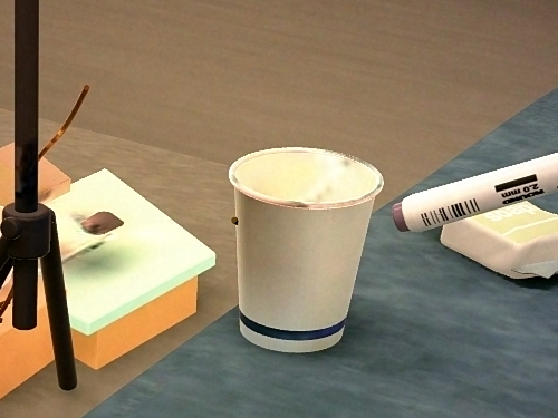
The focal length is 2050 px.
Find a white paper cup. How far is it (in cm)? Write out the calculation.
Location: (282, 193)
Edges: (306, 148), (306, 352)
Size in pixels = 352 − 148 = 204 px
Actual size ≈ 10.6 cm
Depth = focal length × actual size / size in pixels = 2050 × 10.6 / 204 = 106.5 cm
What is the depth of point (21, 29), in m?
2.089
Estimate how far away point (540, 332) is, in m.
1.049
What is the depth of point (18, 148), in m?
2.144
